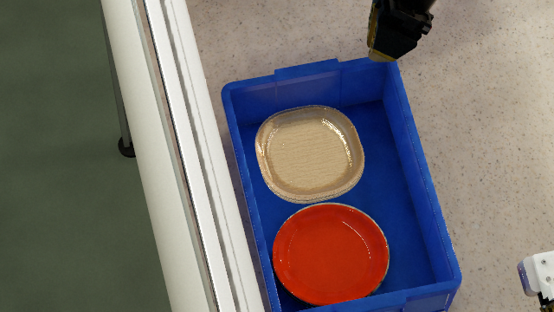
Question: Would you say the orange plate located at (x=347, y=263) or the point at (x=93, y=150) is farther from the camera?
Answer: point at (x=93, y=150)

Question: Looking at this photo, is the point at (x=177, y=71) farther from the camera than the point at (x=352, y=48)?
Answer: no

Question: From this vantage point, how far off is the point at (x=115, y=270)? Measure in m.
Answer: 3.01

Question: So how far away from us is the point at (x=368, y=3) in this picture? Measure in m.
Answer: 2.38

